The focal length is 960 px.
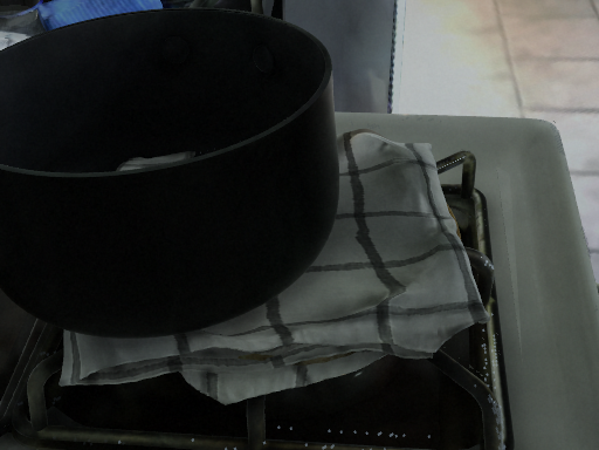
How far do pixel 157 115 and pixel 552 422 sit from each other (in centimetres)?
24.9

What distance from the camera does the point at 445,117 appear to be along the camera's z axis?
624 mm

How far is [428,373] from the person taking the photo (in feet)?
1.592

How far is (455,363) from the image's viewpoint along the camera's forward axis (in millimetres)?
406

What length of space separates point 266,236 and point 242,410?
0.128 m

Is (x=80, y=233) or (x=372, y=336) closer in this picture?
(x=80, y=233)

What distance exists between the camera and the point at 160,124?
50.5 centimetres

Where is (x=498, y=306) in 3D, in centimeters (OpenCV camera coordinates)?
(10.3, 4.2, 49.6)

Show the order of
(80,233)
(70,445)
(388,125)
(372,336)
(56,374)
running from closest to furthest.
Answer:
(80,233), (372,336), (70,445), (56,374), (388,125)

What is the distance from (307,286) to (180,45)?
0.481ft

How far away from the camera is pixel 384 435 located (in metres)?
0.451

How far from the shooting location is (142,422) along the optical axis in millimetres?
461

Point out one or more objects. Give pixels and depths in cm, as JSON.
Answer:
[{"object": "black saucepan", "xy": [130, 89], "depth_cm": 49.1}, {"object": "grate", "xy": [7, 427], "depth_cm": 42.7}]

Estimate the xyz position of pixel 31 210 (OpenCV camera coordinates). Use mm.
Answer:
(-99, -5, 351)

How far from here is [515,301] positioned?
49.8cm

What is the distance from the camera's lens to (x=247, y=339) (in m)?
0.385

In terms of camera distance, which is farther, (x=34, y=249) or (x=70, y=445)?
(x=70, y=445)
